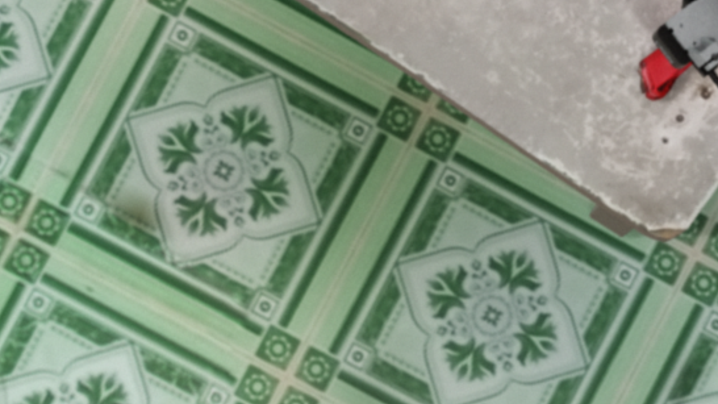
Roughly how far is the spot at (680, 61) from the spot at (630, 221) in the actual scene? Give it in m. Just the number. 0.18
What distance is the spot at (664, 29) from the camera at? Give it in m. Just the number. 4.32
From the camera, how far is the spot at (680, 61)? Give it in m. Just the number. 4.31
